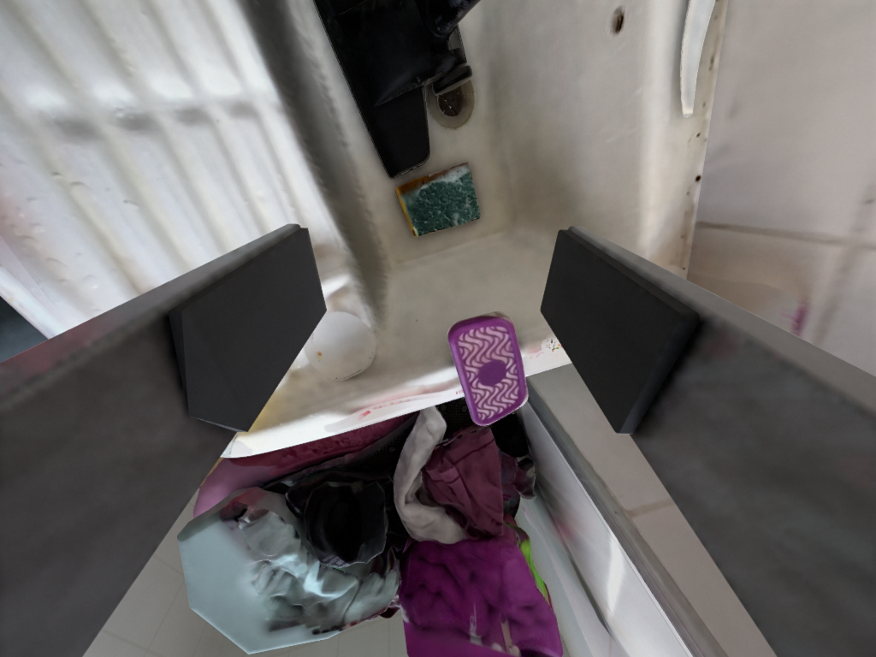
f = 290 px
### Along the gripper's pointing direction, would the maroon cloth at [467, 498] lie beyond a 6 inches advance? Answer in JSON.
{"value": false}

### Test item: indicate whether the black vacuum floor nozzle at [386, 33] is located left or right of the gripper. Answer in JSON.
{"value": "left"}

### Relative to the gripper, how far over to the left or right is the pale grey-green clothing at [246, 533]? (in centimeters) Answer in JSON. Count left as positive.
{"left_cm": 22.0}

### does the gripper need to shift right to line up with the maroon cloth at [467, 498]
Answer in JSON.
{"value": true}

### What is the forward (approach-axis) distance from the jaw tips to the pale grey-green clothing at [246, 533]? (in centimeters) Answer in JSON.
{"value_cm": 6.1}

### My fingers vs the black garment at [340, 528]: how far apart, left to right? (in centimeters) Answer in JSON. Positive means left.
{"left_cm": 11.8}

